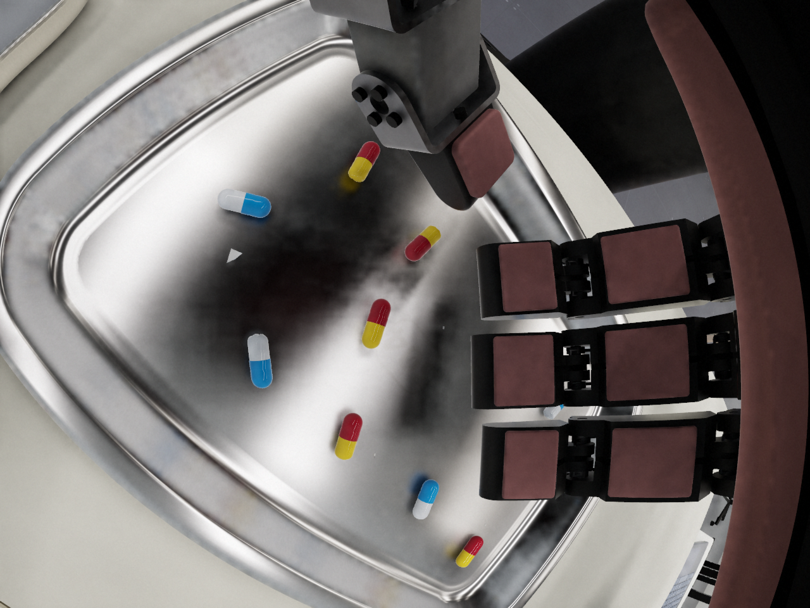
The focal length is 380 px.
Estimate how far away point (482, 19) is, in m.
1.141
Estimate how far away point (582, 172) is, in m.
0.216
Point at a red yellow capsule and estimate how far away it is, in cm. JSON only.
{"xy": [416, 248], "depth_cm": 14.7}
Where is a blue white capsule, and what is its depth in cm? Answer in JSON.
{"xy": [424, 503], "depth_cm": 14.9}
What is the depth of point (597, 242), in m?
0.121
